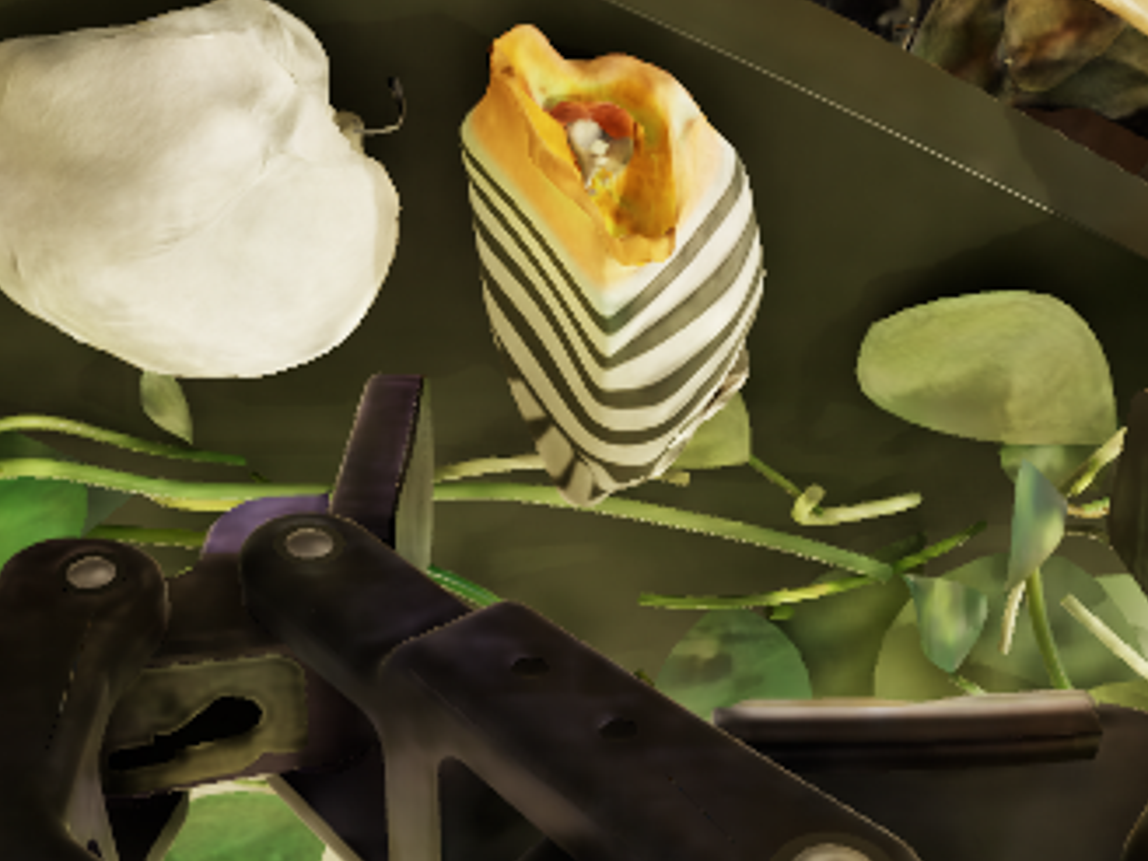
Query: Let's figure out how wide the striped ornament near (673, 267) is.
a) 0.06 metres
b) 0.10 metres
Result: a
Query: Please tell me how long the striped ornament near (673, 267) is.
a) 0.04 metres
b) 0.20 metres
c) 0.09 metres
Result: c
Query: Depth to the striped ornament near (673, 267), please.
a) 0.26 metres
b) 0.50 metres
c) 0.14 metres
d) 0.07 metres
Result: a
